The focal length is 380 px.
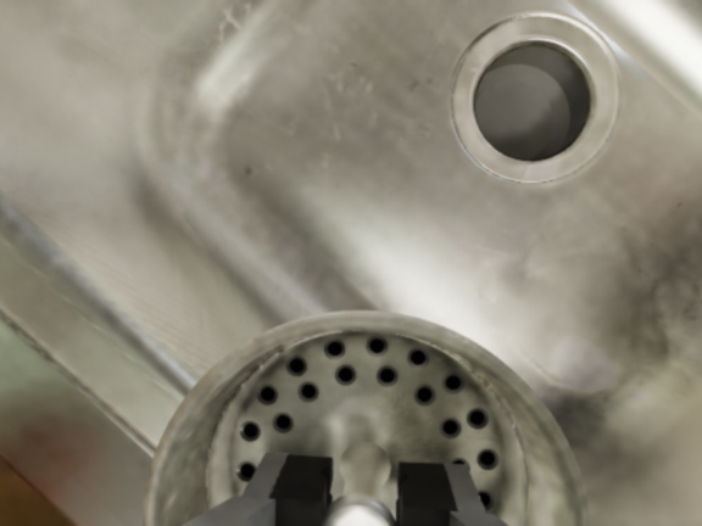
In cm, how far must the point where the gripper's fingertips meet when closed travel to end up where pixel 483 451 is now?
2.9

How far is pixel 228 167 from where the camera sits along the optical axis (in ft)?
0.94

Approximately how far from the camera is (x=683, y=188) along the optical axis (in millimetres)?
261

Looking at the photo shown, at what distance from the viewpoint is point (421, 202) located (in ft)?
0.91

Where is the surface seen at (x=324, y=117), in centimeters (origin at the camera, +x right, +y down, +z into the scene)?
(-1.9, -10.6, 27.9)

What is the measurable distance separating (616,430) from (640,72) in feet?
0.81

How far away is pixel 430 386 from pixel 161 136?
0.854 feet

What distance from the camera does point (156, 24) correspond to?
9.19 inches

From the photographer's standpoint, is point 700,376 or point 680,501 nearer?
point 680,501

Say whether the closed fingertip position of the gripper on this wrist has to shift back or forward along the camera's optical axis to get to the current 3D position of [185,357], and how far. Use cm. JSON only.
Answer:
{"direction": "forward", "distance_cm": 6.0}

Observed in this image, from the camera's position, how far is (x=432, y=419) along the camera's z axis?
0.294 ft

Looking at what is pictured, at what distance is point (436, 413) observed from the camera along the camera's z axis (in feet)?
0.29

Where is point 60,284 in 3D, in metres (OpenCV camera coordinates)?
(-0.102, 0.007, 0.138)

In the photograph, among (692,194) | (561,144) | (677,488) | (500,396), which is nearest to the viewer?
(500,396)

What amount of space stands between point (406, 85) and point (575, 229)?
0.16m

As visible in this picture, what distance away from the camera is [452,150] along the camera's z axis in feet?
0.89

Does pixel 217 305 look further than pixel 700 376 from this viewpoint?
No

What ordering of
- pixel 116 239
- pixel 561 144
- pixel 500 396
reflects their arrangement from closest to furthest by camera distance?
1. pixel 500 396
2. pixel 116 239
3. pixel 561 144

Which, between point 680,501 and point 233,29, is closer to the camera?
point 680,501

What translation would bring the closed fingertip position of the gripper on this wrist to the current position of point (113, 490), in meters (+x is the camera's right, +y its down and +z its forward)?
(-0.090, 0.033, 0.057)

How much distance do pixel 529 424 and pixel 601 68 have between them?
0.29 m

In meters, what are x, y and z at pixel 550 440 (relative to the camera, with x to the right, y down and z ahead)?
(0.034, 0.030, 0.064)

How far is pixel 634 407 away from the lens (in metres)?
0.25

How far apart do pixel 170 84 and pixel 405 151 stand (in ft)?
0.55

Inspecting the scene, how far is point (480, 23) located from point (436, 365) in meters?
0.27

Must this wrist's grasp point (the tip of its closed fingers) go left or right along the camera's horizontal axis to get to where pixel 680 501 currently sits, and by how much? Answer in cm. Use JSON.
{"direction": "right", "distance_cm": 17.2}

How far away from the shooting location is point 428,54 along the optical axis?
0.27 metres
